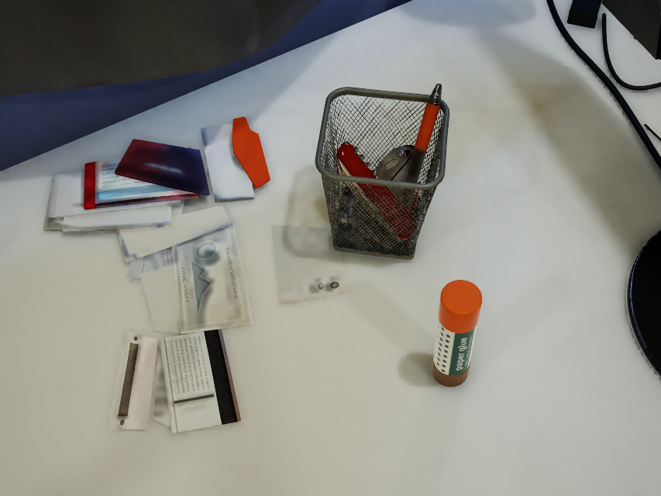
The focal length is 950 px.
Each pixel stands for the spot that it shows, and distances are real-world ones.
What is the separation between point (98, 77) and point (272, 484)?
340mm

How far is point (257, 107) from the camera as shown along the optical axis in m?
0.904

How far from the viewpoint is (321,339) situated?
750 mm

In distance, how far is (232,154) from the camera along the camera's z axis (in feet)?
2.832

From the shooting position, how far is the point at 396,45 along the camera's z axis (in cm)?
95.1

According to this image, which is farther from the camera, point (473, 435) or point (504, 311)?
point (504, 311)

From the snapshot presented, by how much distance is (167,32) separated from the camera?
721 millimetres

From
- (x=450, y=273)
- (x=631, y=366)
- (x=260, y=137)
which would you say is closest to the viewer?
(x=631, y=366)

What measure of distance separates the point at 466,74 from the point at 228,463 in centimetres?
45.1

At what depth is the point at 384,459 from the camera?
0.688 meters

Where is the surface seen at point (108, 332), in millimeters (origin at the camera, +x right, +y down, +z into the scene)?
(-177, 67, 759)

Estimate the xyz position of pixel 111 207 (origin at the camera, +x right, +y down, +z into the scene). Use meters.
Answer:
(-0.190, -0.035, 0.823)

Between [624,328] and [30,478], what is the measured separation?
18.28 inches

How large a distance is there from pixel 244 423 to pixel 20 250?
258 millimetres

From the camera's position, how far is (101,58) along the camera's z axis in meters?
0.730

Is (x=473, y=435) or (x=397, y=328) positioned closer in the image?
(x=473, y=435)

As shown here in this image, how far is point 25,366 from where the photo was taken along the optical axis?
742mm

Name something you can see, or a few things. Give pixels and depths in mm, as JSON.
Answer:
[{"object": "envelope", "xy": [62, 187], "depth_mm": 839}, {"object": "mesh pen holder", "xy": [344, 239], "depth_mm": 804}, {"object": "black cables", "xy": [653, 154], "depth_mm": 847}, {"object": "leaflet", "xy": [127, 191], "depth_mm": 830}, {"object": "white paper", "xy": [128, 216], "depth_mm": 819}, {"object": "clear packet", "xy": [311, 258], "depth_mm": 794}]
